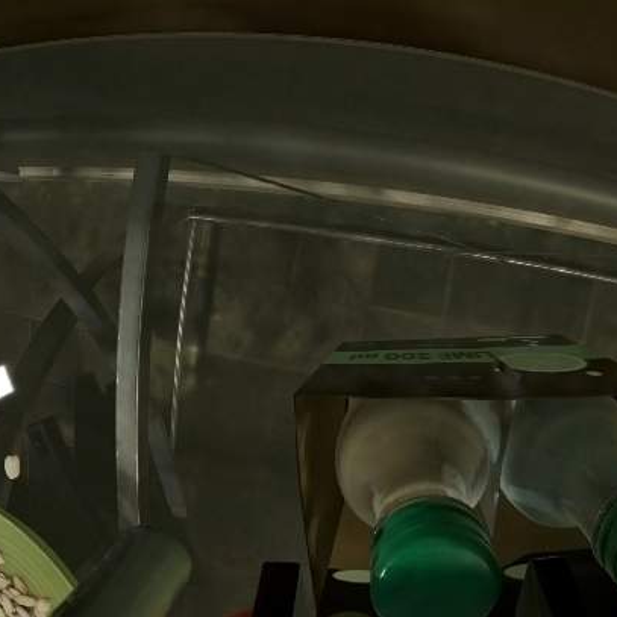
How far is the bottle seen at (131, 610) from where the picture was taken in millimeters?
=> 196 millimetres
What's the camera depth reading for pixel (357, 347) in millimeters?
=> 224 millimetres
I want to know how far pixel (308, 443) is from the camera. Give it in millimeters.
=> 153 millimetres
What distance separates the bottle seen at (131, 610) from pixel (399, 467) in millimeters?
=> 165 millimetres
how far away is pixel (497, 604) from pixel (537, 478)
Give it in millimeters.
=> 39 millimetres
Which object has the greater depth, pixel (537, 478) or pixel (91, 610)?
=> Pixel (91, 610)
